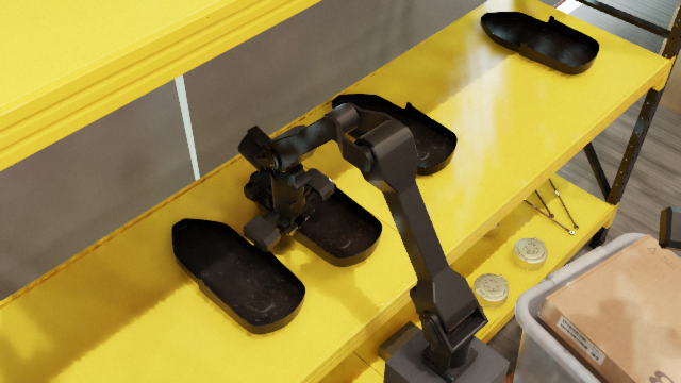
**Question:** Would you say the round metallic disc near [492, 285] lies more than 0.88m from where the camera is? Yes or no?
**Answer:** yes

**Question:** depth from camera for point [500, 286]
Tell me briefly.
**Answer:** Measured from the camera, point [500, 286] is 2.02m away.

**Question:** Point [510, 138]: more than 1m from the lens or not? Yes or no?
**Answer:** yes

